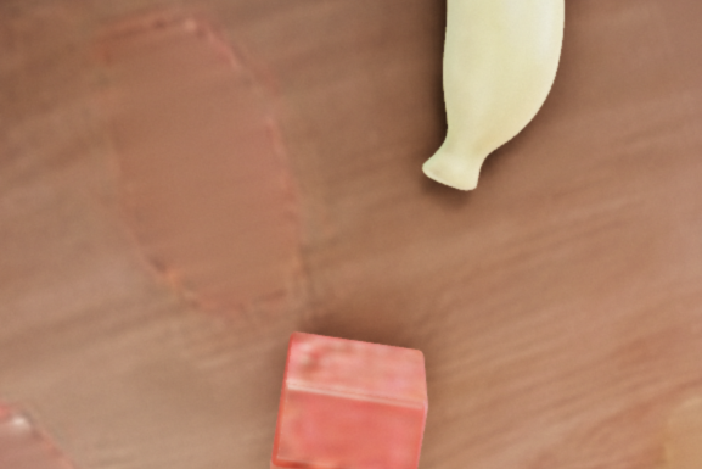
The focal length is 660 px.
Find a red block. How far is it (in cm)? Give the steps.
Location: (331, 386)
Endpoints: (279, 402), (425, 423)
Size in pixels = √((425 - 279)² + (423 - 402)²) = 148 px
Real size ≈ 3.8 cm
Distance = focal length × real size / size in pixels = 660 × 3.8 / 148 = 16.9 cm
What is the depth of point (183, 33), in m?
0.197
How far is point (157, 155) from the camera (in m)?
0.200
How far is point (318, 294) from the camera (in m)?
0.205
